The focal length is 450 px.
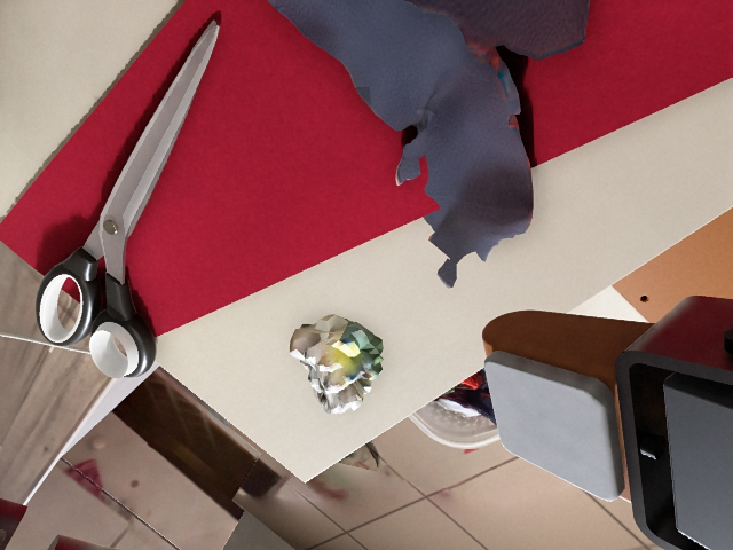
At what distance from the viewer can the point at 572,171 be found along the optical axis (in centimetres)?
17.8

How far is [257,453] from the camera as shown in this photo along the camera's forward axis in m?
1.78

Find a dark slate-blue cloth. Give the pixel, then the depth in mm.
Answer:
(449, 96), 171 mm

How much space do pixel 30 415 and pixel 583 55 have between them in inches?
25.66

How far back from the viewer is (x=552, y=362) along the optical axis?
7.7 cm

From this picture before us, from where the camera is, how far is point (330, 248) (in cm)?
22.8

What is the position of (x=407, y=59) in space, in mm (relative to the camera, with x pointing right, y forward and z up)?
(14, 154, 74)

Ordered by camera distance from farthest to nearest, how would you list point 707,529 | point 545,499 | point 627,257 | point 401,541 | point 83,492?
point 401,541
point 545,499
point 83,492
point 627,257
point 707,529

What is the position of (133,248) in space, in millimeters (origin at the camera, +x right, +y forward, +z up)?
(-139, 270, 16)

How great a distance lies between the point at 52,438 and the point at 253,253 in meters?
0.49

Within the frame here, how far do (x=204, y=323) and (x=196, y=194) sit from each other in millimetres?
89

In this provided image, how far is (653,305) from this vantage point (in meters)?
0.70

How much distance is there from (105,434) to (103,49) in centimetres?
141.2

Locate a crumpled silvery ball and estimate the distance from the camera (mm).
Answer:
(344, 369), 237 mm

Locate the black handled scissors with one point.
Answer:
[112,229]

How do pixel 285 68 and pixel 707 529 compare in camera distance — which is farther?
pixel 285 68

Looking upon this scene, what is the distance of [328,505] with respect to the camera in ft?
5.94

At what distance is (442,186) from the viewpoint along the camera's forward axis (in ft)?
0.64

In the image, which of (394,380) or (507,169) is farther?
(394,380)

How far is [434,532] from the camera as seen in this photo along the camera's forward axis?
5.494 ft
